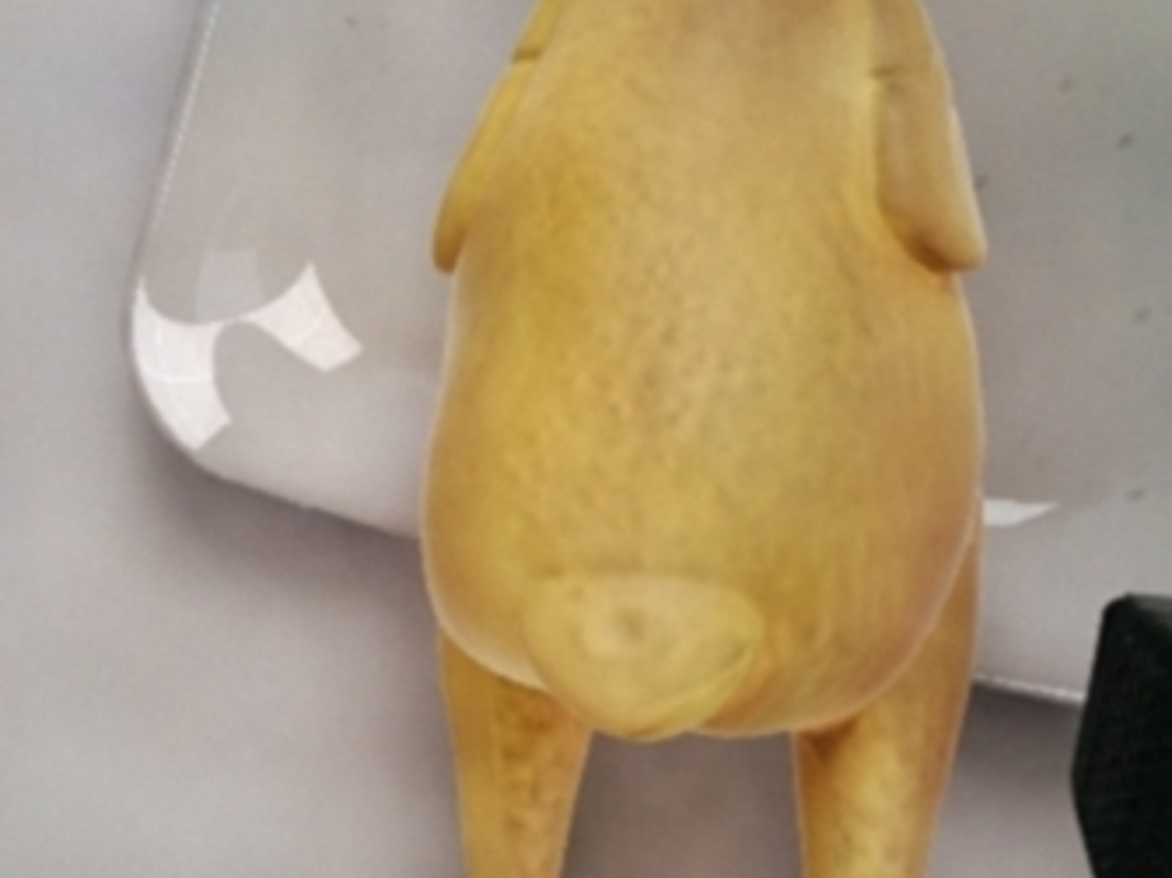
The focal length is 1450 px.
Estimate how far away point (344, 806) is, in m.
0.297
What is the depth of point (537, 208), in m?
0.203
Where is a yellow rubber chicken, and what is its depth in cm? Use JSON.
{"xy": [774, 379], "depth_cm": 18.9}
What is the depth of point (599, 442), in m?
0.189
